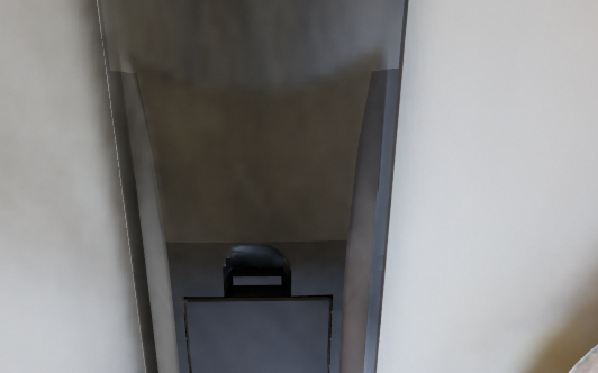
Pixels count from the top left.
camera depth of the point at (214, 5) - 8.1 centimeters.
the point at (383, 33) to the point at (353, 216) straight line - 2.9 centimeters.
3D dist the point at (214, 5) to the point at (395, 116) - 3.4 centimeters.
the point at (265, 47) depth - 8.3 centimeters.
